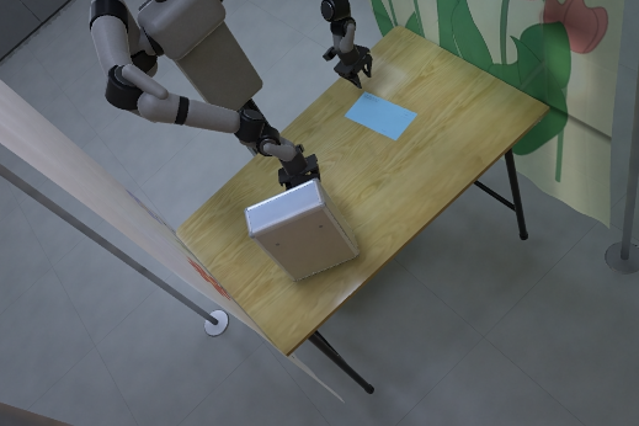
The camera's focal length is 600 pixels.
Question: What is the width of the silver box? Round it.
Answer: 0.2 metres

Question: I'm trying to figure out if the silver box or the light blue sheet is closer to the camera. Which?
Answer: the silver box

